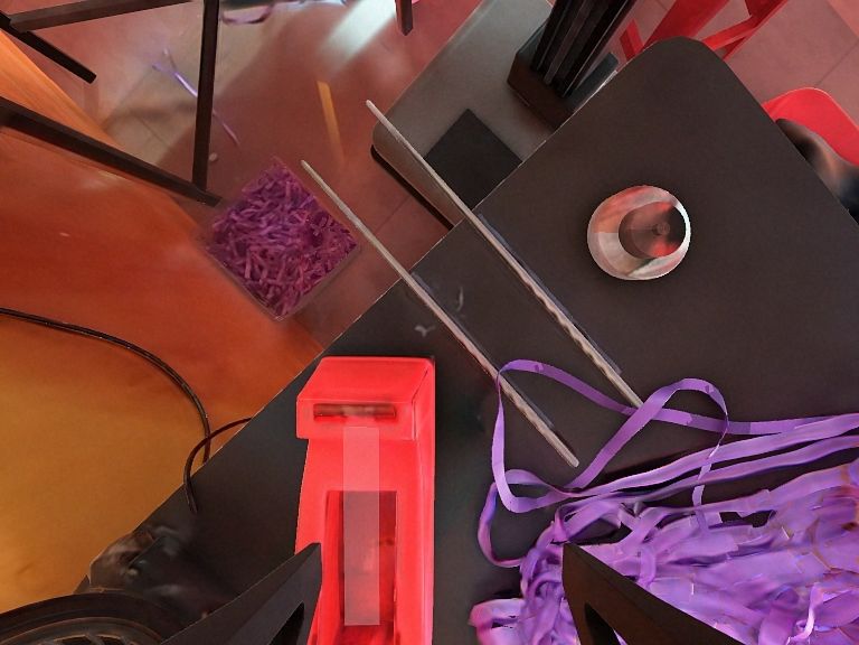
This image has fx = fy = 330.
the thin rod located at <456, 326> side-to-side offset from the gripper axis (centimeters; count right as positive) ... 1.1
offset from gripper axis to the spot at <417, 450> (centimeters; positive means right and down) ... -0.9, -1.5
Euclidean distance to the spot at <645, 494> from fingertips (centimeters) ... 15.1
the thin rod located at <456, 326> offset from the jaw tips along pointing direction (centimeters) ... 8.7
side offset from the jaws to the spot at <537, 498> (centimeters; count right as positive) ... 6.0
jaw tips to the spot at <537, 498> forward along the gripper's pointing direction (centimeters) ... 8.8
